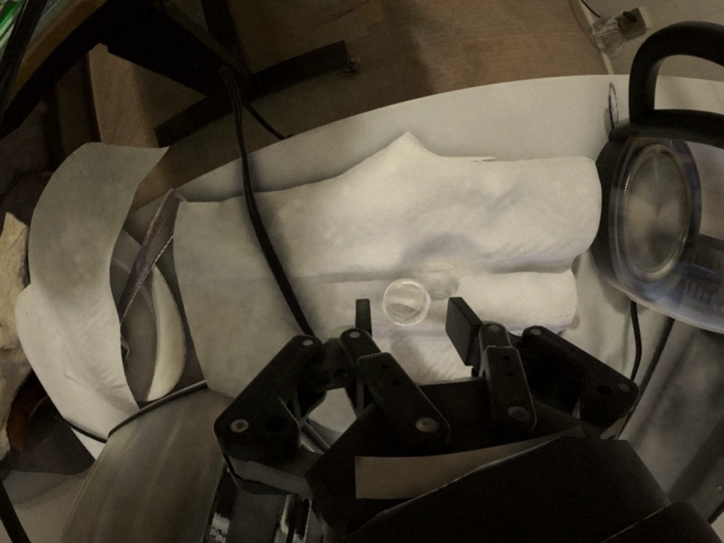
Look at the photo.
Between the clear round lid @ column 406, row 290 and the black power cord @ column 270, row 253, how far is it?
A: 8 inches
B: 4 inches
B

I'm trying to figure out if the white paper sheet @ column 97, row 197 or pixel column 521, row 36 is closer to the camera. Which?
A: the white paper sheet @ column 97, row 197
B: pixel column 521, row 36
A

Report the depth value at pixel column 397, row 314.
A: 5 inches
B: 14 inches
C: 23 inches
D: 8 inches
D

Say which is more distant from the camera: pixel column 328, row 153 or pixel column 343, row 525.
A: pixel column 328, row 153
B: pixel column 343, row 525
A

Which sits in front relative to the camera, pixel column 474, row 416 or pixel column 650, row 112?
A: pixel column 650, row 112
B: pixel column 474, row 416
B

